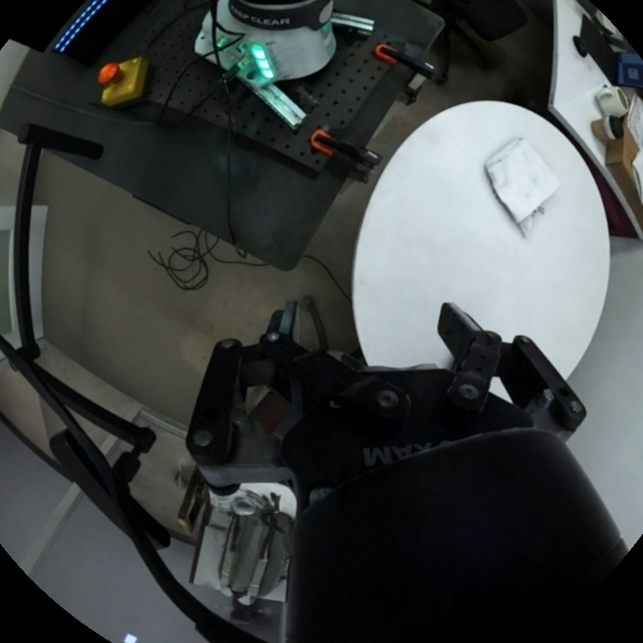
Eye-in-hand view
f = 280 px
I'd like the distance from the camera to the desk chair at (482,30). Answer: 48.6 centimeters
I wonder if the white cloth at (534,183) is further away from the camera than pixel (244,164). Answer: yes
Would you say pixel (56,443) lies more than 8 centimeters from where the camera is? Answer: yes
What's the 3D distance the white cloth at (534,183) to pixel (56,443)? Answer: 90.4 centimeters
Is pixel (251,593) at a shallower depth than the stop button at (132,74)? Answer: no
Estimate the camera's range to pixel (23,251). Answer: 22.5 centimeters
